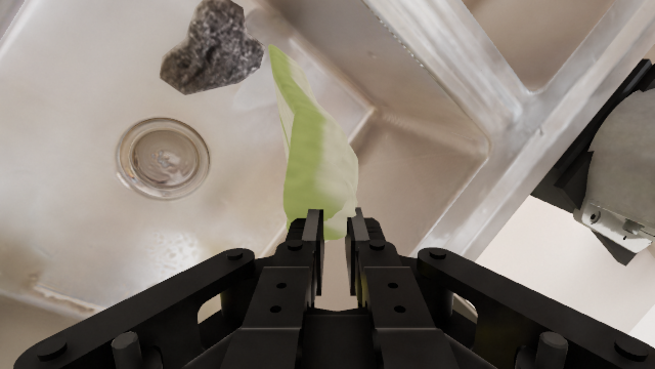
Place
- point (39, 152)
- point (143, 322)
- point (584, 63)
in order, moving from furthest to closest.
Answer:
point (39, 152) > point (584, 63) > point (143, 322)

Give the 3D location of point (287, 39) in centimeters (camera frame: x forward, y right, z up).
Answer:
(44.6, -5.2, 18.6)

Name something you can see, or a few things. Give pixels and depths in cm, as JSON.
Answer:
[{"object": "green white scrap", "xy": [314, 140], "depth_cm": 15.1}, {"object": "basin drain strainer", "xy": [162, 152], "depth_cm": 48.9}]

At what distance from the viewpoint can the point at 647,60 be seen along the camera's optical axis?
1.156 feet

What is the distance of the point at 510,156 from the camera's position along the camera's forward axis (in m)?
0.33

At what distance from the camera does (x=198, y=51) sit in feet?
1.34

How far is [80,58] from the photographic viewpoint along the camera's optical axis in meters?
0.39

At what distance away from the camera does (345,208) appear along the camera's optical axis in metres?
0.14

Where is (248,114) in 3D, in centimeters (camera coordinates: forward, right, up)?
(47.4, -10.8, 9.6)

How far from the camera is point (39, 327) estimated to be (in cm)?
42.4

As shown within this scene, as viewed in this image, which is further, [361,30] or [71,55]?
[71,55]

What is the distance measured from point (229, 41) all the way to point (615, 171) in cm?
43.7

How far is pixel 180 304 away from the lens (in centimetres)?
8.6

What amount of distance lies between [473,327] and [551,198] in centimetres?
44.8

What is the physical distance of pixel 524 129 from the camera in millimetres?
326

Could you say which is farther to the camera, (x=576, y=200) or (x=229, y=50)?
(x=229, y=50)

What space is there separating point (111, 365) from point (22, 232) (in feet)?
1.59

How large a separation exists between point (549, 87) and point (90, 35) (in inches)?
18.71
